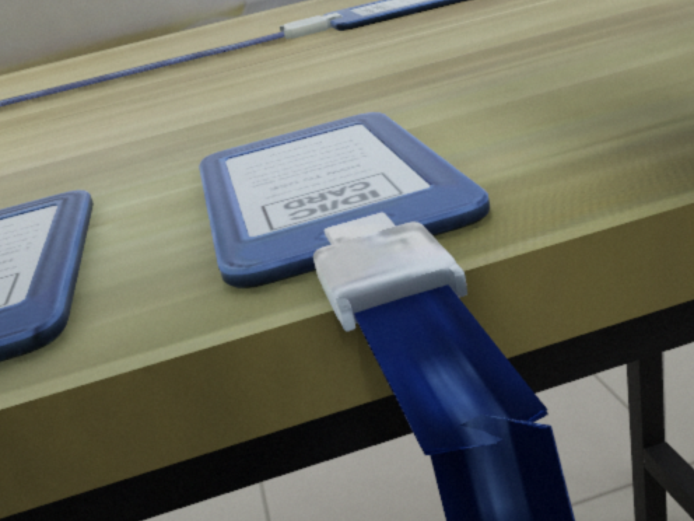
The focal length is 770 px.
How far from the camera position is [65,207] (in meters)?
0.250

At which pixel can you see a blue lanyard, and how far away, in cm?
(273, 37), 51.6 cm

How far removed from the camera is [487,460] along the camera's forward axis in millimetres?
114

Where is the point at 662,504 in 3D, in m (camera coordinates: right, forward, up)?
(0.406, 0.977, -0.315)

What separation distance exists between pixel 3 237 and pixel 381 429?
130 mm

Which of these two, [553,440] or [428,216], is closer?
[553,440]

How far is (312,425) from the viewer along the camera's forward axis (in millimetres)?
207

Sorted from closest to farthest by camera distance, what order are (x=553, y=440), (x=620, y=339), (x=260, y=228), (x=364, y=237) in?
1. (x=553, y=440)
2. (x=364, y=237)
3. (x=260, y=228)
4. (x=620, y=339)

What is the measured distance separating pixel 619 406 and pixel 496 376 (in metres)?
1.207

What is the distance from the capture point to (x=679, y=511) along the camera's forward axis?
1.021 metres

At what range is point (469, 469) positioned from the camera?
4.56 inches

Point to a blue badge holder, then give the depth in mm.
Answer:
(283,223), 199 mm

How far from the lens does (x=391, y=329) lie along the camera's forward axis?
0.144 metres

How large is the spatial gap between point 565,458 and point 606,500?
0.336 feet

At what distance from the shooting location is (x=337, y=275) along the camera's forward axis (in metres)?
0.158

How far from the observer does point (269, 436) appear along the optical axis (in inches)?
8.06

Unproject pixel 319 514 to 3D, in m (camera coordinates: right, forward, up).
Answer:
(-0.041, 1.157, -0.386)

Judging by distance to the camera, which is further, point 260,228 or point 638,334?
point 638,334
